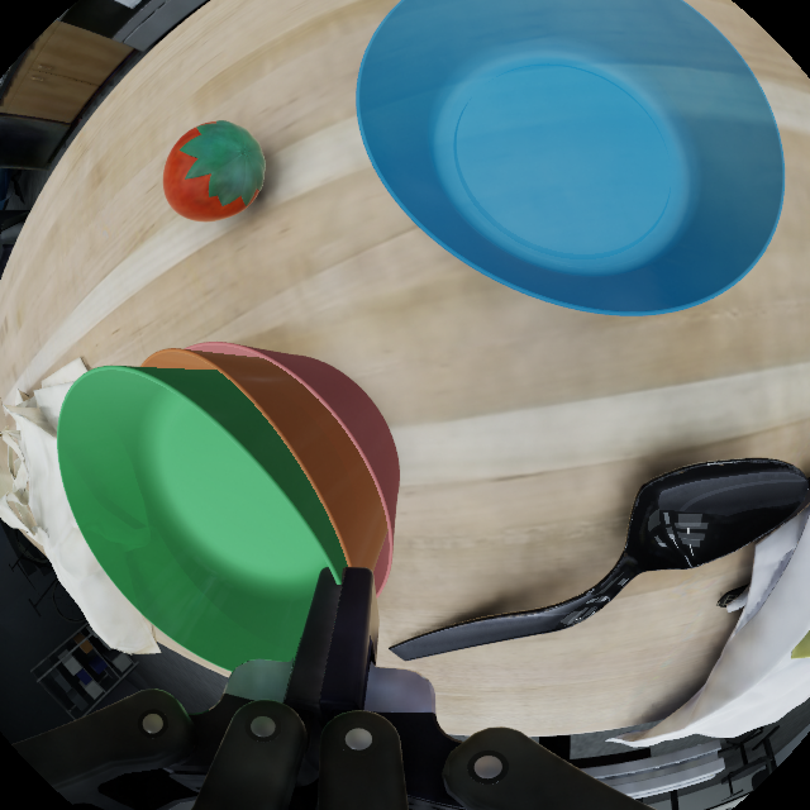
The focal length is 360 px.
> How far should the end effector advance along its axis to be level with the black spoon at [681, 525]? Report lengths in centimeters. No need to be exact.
It's 3 cm.
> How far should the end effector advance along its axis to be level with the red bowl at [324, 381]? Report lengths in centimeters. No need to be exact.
It's 4 cm.
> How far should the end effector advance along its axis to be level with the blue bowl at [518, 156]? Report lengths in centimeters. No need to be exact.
It's 5 cm.
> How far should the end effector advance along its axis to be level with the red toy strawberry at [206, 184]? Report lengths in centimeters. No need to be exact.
It's 5 cm.
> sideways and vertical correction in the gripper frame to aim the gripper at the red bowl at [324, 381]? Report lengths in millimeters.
It's 11 mm left and 45 mm up in the gripper's frame.
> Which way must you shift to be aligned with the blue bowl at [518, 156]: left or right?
Right.
